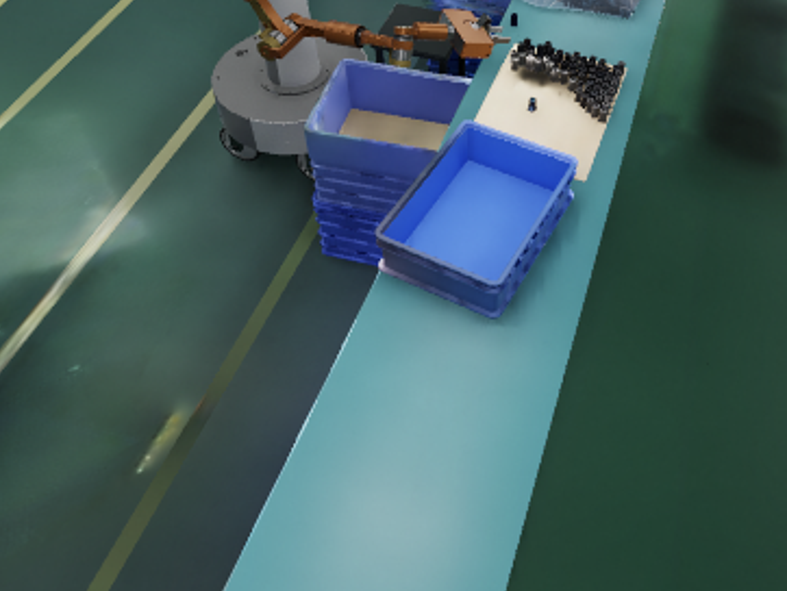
Find the depth of the blue tub located at (494,237).

1.84m

Can I get the width of the blue tub located at (494,237)?

0.31m

